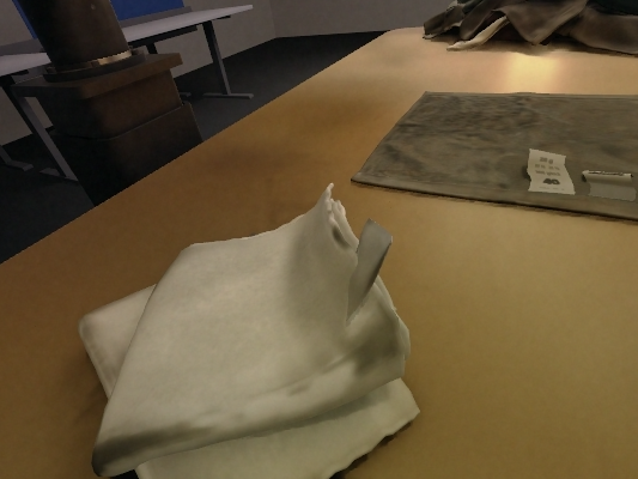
Tell me the distance between the camera and the heaped grey towel located at (538,13). Answer in cm. Number only.
=> 67.7
I need to know which is nearer the camera, pixel (58,116) or the folded white towel located at (235,310).
=> folded white towel located at (235,310)
From the viewpoint of this shot, is pixel (363,55) under 200 cm away? True or false?
=> true
What's the camera depth reading for pixel (415,432) (cm)? Number only.
=> 17.1
Let me know whether pixel (541,92) is farther from the camera than 100 cm. True or false?
=> false
